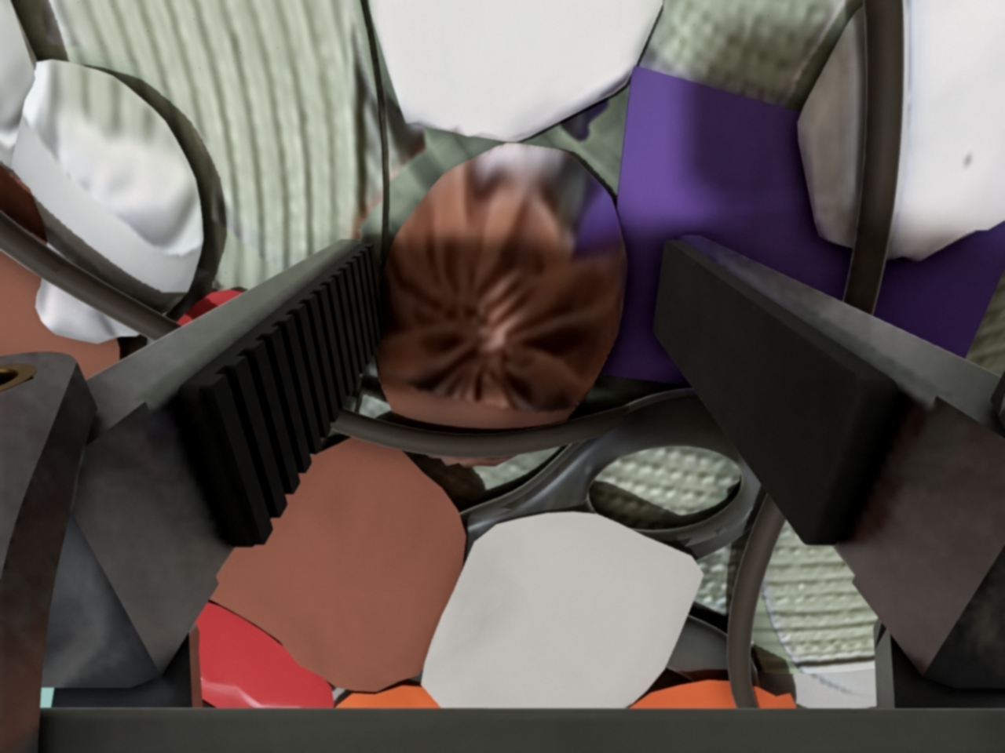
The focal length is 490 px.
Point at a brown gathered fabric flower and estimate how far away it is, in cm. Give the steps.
Position in the image: (529, 264)
Opposite edges: (380, 282), (624, 296)
Apparent size = √((624 − 380)² + (296 − 282)²) = 244 px
Physical size ≈ 5.3 cm
Distance = focal length × physical size ÷ apparent size = 490 × 5.3 ÷ 244 = 10.6 cm
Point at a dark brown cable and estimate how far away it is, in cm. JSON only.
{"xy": [872, 229], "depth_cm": 9.1}
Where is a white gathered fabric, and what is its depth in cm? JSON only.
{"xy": [99, 180], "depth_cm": 9.5}
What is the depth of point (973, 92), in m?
0.094
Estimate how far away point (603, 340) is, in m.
0.107
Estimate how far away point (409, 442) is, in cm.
10.5
